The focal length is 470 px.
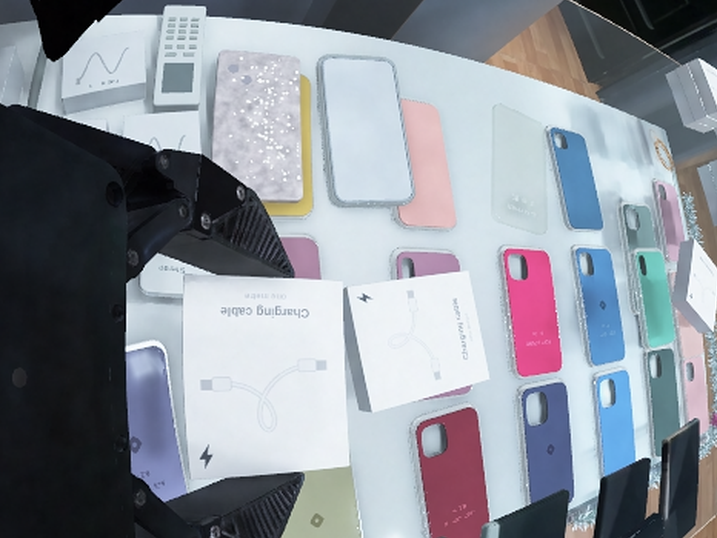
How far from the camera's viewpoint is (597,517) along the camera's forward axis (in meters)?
0.283

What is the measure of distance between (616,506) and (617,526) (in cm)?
1.8

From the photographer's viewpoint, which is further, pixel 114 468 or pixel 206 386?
pixel 206 386

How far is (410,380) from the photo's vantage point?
0.248 metres

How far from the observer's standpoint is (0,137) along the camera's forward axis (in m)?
0.056

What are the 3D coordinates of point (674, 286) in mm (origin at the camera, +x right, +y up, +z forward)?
(320, -11, 399)

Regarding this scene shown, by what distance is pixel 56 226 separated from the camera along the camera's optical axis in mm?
68

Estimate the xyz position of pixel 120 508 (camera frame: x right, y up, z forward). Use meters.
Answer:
(-0.046, -0.041, 0.071)

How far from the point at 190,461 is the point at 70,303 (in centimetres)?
11.6

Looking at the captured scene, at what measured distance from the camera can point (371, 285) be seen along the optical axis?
252mm

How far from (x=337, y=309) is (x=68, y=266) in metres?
0.137

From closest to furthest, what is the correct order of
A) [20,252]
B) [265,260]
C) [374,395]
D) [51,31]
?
[51,31], [20,252], [265,260], [374,395]

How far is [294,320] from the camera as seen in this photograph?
0.191 m

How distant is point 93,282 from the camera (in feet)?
0.248

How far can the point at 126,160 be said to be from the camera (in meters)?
0.111

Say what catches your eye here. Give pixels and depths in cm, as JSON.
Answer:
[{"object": "white cable box", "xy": [286, 368], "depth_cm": 18.6}]

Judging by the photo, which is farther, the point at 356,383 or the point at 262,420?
the point at 356,383

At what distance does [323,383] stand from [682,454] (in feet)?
1.180
